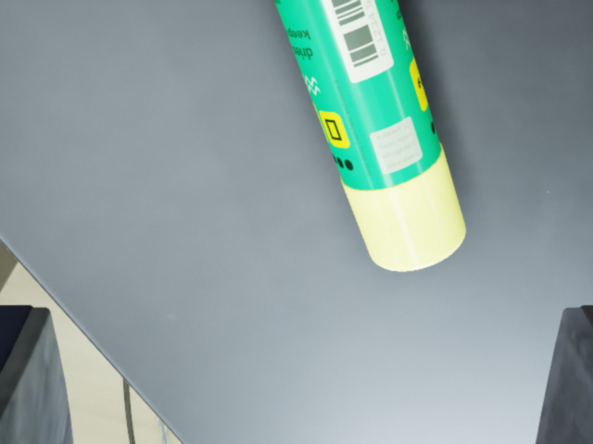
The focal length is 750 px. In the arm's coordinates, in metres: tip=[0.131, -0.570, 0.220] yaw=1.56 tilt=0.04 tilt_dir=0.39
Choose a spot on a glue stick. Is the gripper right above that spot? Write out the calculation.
Glue stick: at (392, 119)
Where the gripper would land: (294, 46)
Gap right in the picture: about 0.025 m
Gap up in the picture: about -0.017 m
Picture right, in the arm's axes = (cos(yaw), sin(yaw)) = (cos(1.56), sin(1.56)) = (0.011, 1.000)
Picture up, in the arm's axes = (-sin(yaw), cos(yaw)) = (-1.000, 0.011)
Move = gap right * picture right + gap up * picture up = 0.025 * (0.011, 1.000) + (-0.017) * (-1.000, 0.011) = (0.017, 0.025) m
Goal = tip + move = (0.131, -0.570) + (0.017, 0.025) = (0.148, -0.545) m
Length of the move = sqrt(0.017^2 + 0.025^2) = 0.030 m
Lined up (within 0.02 m)? 0.030 >= 0.02, so no
